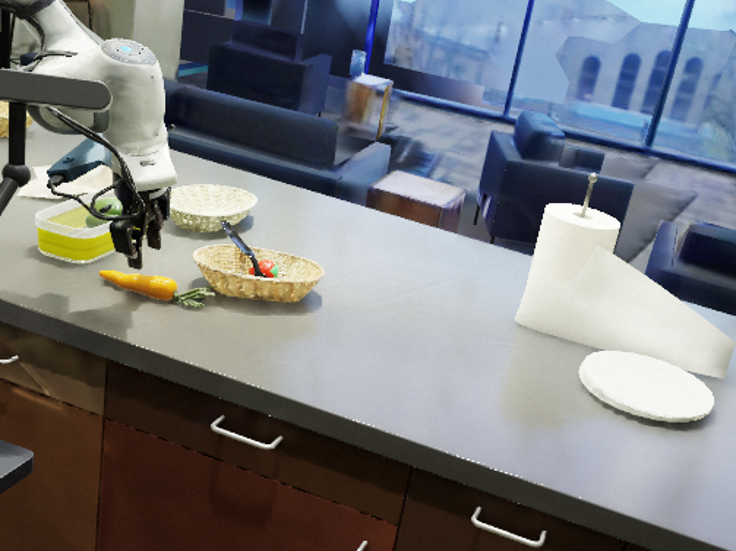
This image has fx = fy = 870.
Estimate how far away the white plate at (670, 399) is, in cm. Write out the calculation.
Real span: about 22.5 cm
Edge pixels: (583, 365), (713, 404)
Apparent span = sqrt((713 - 583)^2 + (404 - 365)^2) = 136 px
Depth = focal length * real span / apparent span = 870 * 22.5 / 136 = 143.9 cm
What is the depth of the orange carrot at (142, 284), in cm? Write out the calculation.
Real span: about 17.3 cm
Edge pixels: (101, 277), (206, 296)
Apparent span = sqrt((206 - 101)^2 + (296 - 277)^2) = 107 px
Depth = focal length * real span / apparent span = 870 * 17.3 / 107 = 140.7 cm
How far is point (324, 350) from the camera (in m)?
1.388
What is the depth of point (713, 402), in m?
1.461
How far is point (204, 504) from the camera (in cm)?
135.5
